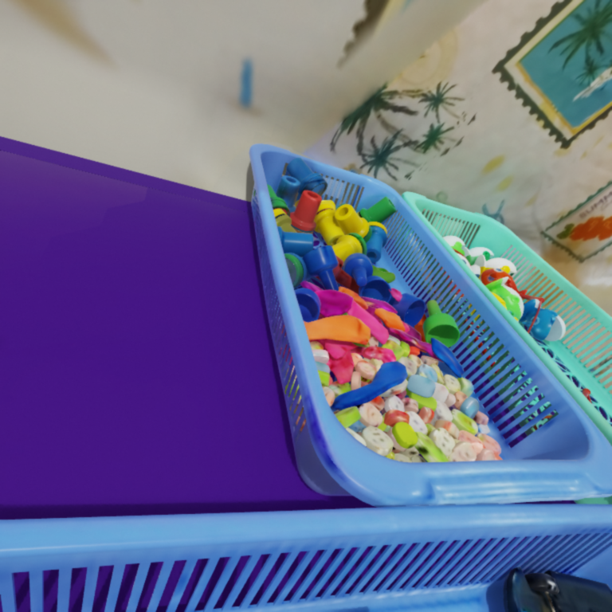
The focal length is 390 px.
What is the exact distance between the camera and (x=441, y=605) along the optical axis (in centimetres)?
13.1

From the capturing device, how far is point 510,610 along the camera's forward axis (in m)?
0.13

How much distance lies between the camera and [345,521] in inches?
3.79

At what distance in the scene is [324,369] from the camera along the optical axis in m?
0.18

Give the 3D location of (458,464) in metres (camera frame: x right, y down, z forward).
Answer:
(0.048, 0.050, 0.122)

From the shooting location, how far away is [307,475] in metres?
0.14

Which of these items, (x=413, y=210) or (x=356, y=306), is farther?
(x=413, y=210)

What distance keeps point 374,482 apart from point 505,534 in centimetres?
4.7

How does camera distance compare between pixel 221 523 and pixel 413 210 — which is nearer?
pixel 221 523

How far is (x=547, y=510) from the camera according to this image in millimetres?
124

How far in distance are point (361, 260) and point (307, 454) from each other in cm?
15.1

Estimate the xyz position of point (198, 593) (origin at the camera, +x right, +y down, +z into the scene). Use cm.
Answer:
(-2.6, 7.0, 9.4)

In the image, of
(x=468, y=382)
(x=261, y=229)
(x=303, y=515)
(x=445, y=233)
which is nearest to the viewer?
(x=303, y=515)

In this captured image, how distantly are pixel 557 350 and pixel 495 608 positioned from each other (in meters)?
0.23

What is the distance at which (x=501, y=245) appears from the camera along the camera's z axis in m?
0.38

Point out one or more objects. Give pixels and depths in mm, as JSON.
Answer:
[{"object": "blue plastic toy", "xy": [320, 186], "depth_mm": 302}, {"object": "small eraser", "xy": [425, 386], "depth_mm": 195}, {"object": "blue basket", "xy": [123, 541], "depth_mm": 76}, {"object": "green basket", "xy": [500, 233], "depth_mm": 380}]

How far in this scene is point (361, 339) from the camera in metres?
0.19

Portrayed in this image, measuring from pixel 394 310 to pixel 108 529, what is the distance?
0.20 meters
